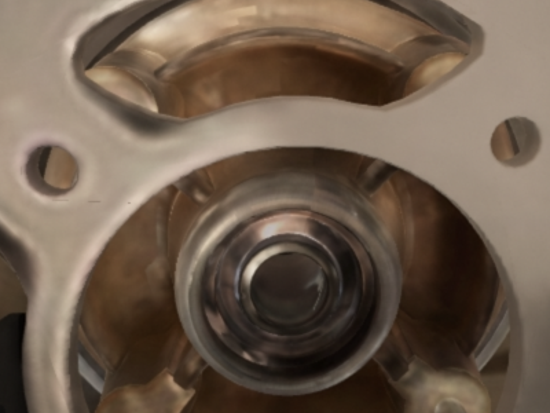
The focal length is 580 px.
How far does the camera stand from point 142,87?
0.122m

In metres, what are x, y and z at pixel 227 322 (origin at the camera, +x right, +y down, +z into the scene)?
(-0.010, 0.025, 0.129)

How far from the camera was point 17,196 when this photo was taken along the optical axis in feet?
0.308

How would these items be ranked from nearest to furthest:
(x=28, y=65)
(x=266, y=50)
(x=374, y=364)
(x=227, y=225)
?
1. (x=28, y=65)
2. (x=227, y=225)
3. (x=266, y=50)
4. (x=374, y=364)

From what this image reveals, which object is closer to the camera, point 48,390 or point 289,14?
point 48,390

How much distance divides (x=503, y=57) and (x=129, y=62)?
8.2cm

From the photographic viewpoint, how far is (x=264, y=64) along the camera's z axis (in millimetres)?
142

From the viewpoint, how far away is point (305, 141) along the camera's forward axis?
92 mm

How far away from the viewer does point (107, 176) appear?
0.306 ft

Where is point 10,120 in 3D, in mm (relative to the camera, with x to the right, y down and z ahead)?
(-42, -14, 90)

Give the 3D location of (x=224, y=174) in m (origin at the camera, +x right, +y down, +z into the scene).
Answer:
(-0.012, -0.008, 0.133)

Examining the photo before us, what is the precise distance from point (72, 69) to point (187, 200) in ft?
0.177

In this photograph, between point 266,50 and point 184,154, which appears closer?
point 184,154

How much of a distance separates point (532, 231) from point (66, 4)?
3.31 inches

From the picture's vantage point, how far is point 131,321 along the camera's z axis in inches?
6.29

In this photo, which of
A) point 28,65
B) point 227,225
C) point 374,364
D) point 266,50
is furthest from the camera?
point 374,364

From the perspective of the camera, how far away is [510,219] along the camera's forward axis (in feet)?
0.317

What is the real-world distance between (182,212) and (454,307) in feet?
0.253

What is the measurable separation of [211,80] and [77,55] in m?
0.054

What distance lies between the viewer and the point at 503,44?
8.9 centimetres

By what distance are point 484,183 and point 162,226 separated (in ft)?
0.293

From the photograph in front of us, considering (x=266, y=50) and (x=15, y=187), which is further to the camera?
(x=266, y=50)

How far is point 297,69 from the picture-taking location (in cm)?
14.3
